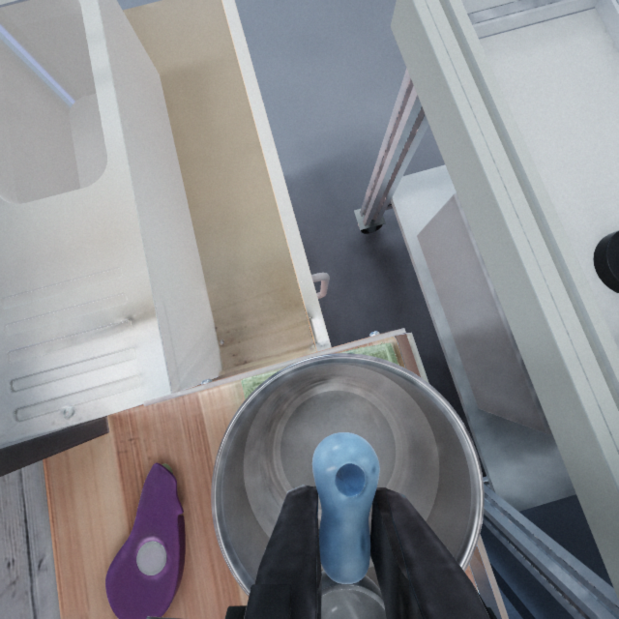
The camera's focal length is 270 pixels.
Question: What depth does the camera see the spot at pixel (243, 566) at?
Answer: Roughly 4.7 inches from the viewpoint.

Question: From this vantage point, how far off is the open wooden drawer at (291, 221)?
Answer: Estimated at 11.0 inches.

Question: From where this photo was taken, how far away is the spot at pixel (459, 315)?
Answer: 18.3 inches.

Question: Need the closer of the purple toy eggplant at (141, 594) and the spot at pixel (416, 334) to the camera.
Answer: The purple toy eggplant at (141, 594), by the look of it.

